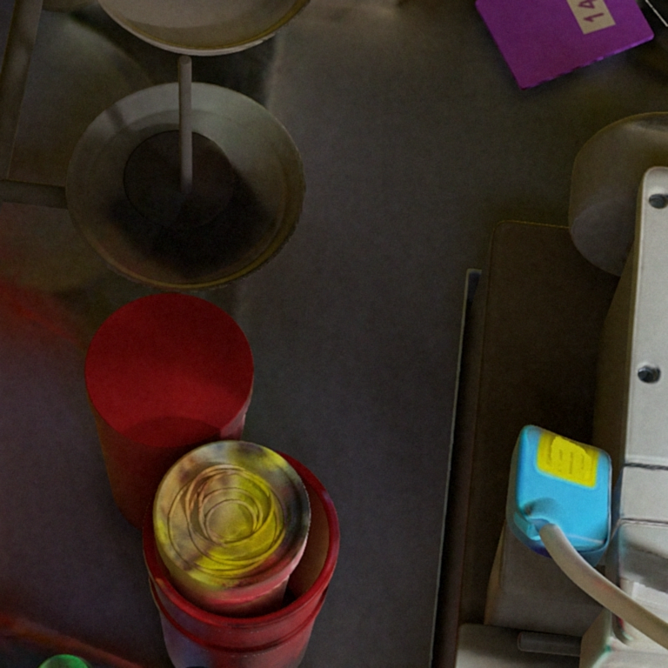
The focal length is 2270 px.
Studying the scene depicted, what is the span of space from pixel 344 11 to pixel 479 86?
76 millimetres

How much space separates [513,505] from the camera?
77.5 cm

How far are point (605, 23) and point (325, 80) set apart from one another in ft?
0.449

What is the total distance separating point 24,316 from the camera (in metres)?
1.011

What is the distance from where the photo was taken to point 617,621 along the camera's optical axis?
0.759 metres

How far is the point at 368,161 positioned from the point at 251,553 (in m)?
0.280

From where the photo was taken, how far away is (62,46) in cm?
107.3

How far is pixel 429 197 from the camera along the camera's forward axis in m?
1.048

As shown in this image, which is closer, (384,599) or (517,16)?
(384,599)

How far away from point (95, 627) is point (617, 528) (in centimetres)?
26.6

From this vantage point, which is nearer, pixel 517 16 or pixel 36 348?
pixel 36 348

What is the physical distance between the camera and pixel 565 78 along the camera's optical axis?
1.080 m

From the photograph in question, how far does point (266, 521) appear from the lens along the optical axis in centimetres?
83.3

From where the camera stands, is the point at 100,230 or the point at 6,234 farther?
the point at 6,234

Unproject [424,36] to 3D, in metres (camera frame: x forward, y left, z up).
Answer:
(1.086, -0.043, 0.143)

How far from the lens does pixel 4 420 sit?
989 mm

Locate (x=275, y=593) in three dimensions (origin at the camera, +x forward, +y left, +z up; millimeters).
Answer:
(866, 22, -99)
